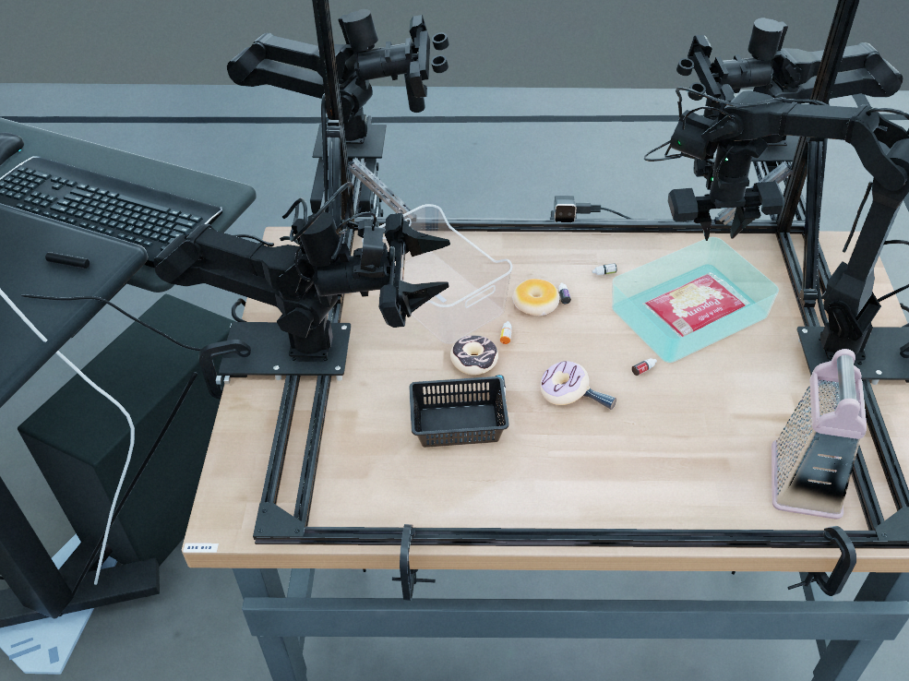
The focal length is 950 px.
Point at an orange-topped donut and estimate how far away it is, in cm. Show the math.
Location: (532, 290)
Endpoints: (512, 297), (559, 297)
Span in the image = 559 − 512 = 47 px
Physical span ≈ 8.6 cm
Depth = focal length × physical span / span in the image = 950 × 8.6 / 47 = 173.8 cm
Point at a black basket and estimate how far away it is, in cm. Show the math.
Location: (445, 424)
Endpoints: (410, 415), (506, 408)
Span in the image = √((506 − 410)² + (415 − 408)²) = 96 px
Physical span ≈ 15.3 cm
Depth = focal length × physical span / span in the image = 950 × 15.3 / 96 = 151.4 cm
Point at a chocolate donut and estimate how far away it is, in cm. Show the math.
Location: (486, 363)
Endpoints: (450, 354), (498, 354)
Span in the image = 498 − 450 = 48 px
Physical span ≈ 8.2 cm
Depth = focal length × physical span / span in the image = 950 × 8.2 / 48 = 162.3 cm
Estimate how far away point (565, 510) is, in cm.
145.3
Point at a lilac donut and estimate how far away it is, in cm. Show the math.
Location: (569, 395)
Endpoints: (542, 394), (586, 371)
Span in the image = √((586 − 542)² + (394 − 371)²) = 50 px
Physical span ≈ 8.2 cm
Depth = focal length × physical span / span in the image = 950 × 8.2 / 50 = 155.8 cm
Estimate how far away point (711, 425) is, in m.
1.57
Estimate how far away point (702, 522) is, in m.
1.44
